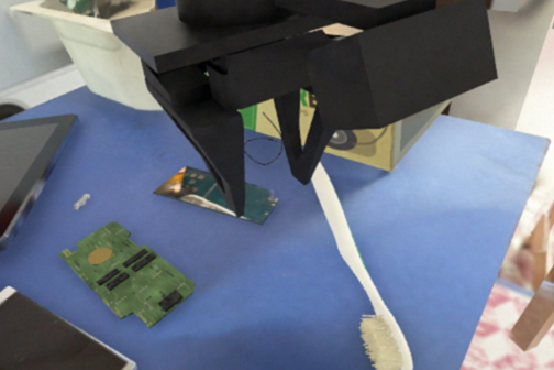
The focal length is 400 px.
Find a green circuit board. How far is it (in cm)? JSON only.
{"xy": [158, 285], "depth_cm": 23.9}
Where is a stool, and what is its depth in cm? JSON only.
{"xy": [545, 300], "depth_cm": 92.7}
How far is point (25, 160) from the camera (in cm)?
34.2
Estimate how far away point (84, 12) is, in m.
0.40
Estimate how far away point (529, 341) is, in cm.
98.1
